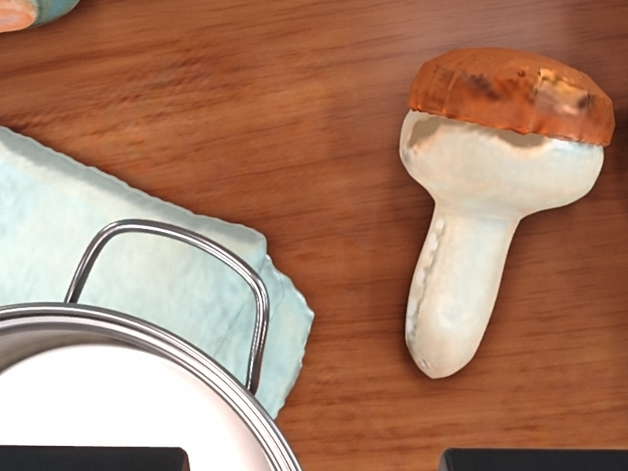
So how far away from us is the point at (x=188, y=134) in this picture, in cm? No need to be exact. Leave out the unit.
25
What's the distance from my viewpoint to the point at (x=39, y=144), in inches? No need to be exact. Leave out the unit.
10
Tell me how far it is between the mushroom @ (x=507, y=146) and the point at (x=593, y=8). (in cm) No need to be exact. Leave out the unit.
8
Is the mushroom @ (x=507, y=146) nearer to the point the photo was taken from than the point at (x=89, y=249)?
no
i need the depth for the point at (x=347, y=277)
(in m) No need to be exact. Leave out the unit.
0.24
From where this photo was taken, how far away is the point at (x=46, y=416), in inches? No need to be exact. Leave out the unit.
7
